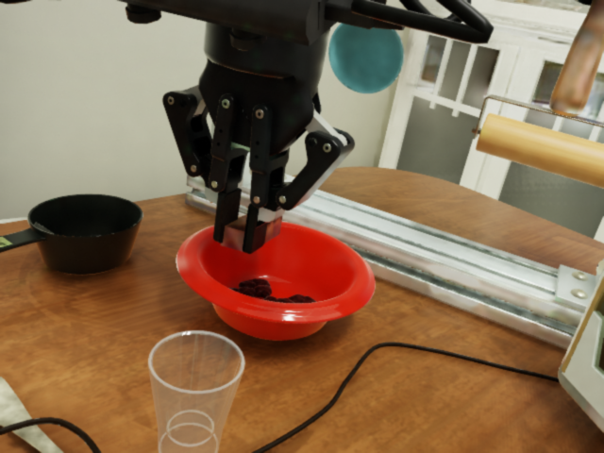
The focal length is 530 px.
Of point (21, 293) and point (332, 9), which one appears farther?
point (21, 293)

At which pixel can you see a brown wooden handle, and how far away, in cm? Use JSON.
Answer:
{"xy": [570, 79], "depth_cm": 39.8}

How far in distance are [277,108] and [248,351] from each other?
169 millimetres

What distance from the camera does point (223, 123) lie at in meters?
0.34

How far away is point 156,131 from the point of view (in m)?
1.88

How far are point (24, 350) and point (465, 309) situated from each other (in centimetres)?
34.6

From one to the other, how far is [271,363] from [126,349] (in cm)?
9.7

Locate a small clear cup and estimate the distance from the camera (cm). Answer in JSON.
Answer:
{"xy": [205, 371], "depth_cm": 28.9}

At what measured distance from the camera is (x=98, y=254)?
41.3cm

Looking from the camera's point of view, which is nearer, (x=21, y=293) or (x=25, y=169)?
(x=21, y=293)

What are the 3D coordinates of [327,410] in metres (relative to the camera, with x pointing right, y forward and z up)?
(0.015, 0.328, -0.114)

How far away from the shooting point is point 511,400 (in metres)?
0.37

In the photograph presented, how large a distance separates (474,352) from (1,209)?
1684 mm

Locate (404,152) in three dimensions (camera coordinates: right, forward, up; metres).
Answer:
(0.431, 2.225, 0.312)

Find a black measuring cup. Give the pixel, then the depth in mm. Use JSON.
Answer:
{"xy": [109, 212], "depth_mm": 476}

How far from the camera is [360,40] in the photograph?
501 millimetres

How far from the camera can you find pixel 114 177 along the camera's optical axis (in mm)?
1864

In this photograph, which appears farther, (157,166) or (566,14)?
(157,166)

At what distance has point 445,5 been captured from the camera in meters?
0.19

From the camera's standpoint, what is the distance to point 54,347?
1.125ft
